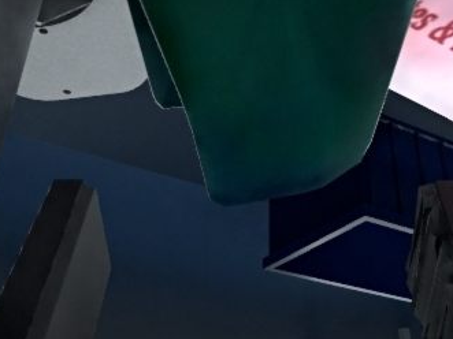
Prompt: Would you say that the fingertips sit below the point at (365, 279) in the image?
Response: no

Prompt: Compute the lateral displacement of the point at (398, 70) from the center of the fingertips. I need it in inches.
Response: 1.9 in to the right

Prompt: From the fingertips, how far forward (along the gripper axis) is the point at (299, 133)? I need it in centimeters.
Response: 3.9 cm

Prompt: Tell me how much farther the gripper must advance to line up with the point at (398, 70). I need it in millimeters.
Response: 86 mm

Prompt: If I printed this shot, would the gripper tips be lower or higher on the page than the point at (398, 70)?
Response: lower

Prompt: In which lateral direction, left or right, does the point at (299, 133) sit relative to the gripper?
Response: right

